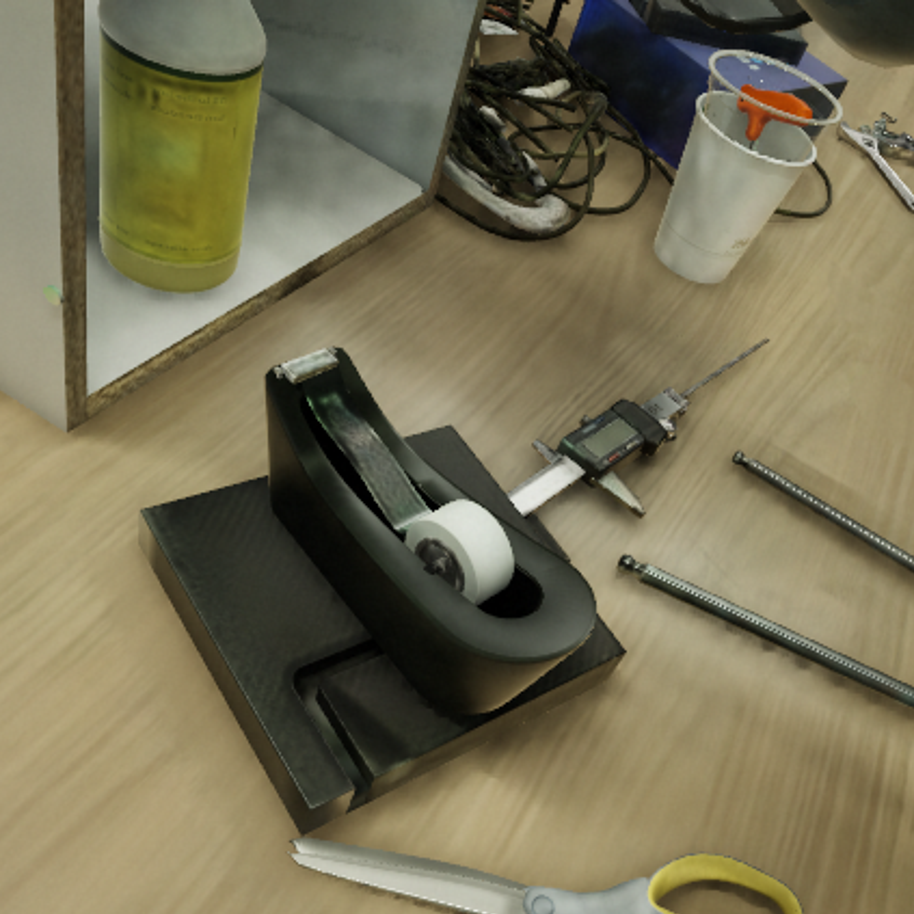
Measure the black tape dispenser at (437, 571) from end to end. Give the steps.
Physical span ≈ 15.1 cm
Opposite edges: (265, 399), (542, 676)
Span in the image = sqrt((542 - 265)^2 + (676 - 399)^2) = 392 px
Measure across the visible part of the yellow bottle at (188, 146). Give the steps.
Physical span ≈ 6.8 cm
Opposite edges: (99, 146), (252, 146)
Span in the image = 252 - 99 = 153 px
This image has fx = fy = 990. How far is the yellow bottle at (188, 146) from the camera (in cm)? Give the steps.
Depth = focal length * physical span / span in the image = 990 * 6.8 / 153 = 44.0 cm
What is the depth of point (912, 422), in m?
0.696
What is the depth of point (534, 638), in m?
0.349
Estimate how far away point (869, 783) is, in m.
0.467
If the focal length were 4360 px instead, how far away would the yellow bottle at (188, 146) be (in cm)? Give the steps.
Depth = focal length * physical span / span in the image = 4360 * 6.8 / 153 = 193.8 cm
